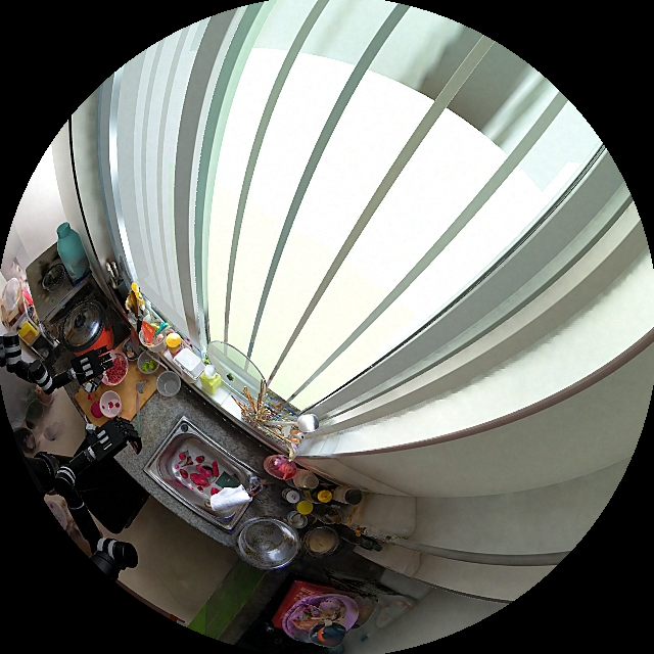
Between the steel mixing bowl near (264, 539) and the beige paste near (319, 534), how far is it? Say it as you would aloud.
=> Two hundred fifty-six millimetres.
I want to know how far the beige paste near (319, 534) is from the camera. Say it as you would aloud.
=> Seven hundred fifty-two millimetres.
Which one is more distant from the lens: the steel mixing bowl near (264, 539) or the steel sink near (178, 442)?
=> The steel sink.
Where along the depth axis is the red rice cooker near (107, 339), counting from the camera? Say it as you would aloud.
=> Seven hundred thirty-nine millimetres.
